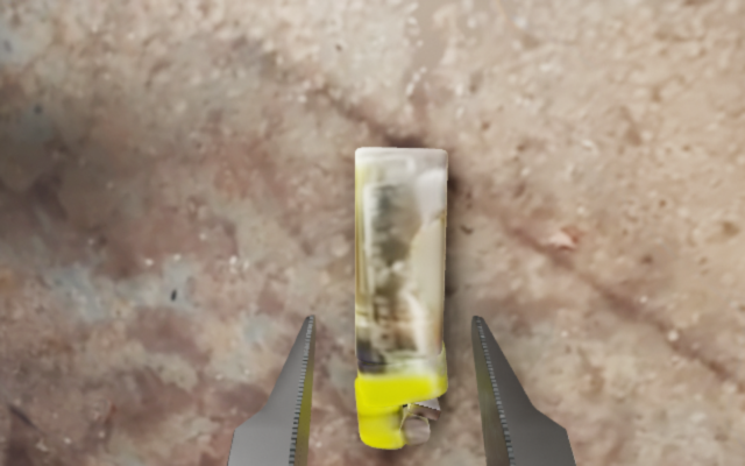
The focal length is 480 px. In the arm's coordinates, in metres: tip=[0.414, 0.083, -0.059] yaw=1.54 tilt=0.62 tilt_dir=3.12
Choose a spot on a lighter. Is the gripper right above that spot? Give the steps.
Lighter: pixel (398, 223)
Spot straight below the gripper: (392, 306)
Offset right in the picture ≈ 0.001 m
Offset up in the picture ≈ 0.026 m
Picture right, in the arm's axes = (cos(yaw), sin(yaw)) = (cos(1.54), sin(1.54)) = (0.031, 1.000)
Picture up, in the arm's axes = (-sin(yaw), cos(yaw)) = (-1.000, 0.031)
Move = offset right * picture right + offset up * picture up = 0.001 * (0.031, 1.000) + 0.026 * (-1.000, 0.031) = (-0.026, 0.002) m
Goal = tip + move = (0.414, 0.083) + (-0.026, 0.002) = (0.388, 0.085) m
Distance to move = sqrt((-0.026)^2 + 0.002^2) = 0.026 m
Lined up (within 0.02 m)? 0.026 >= 0.02, so no
